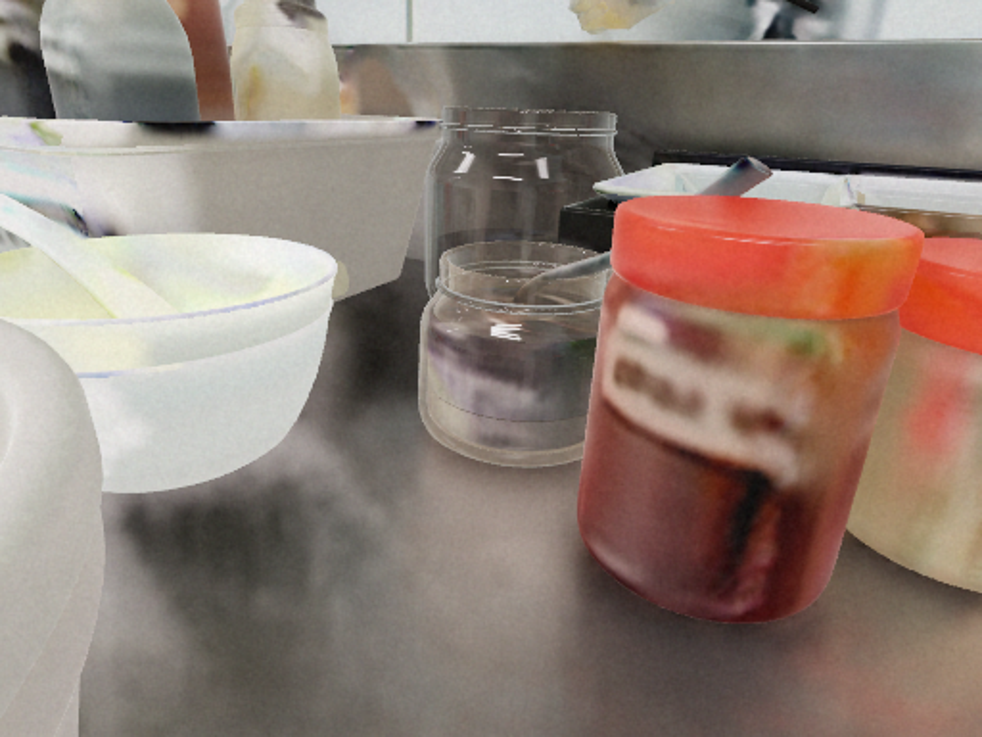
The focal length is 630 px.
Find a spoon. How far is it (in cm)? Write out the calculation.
Location: (70, 254)
Endpoints: (71, 277), (93, 247)
Size in pixels = sqrt((93 - 71)^2 + (277 - 247)^2) = 37 px
Actual size: about 1.3 cm
Depth = focal length * actual size / size in pixels = 630 * 1.3 / 37 = 22.1 cm
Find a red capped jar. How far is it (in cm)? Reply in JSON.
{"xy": [739, 519], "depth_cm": 13.0}
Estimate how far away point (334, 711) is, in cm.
11.9
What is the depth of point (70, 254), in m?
0.207
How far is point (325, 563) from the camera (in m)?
0.157
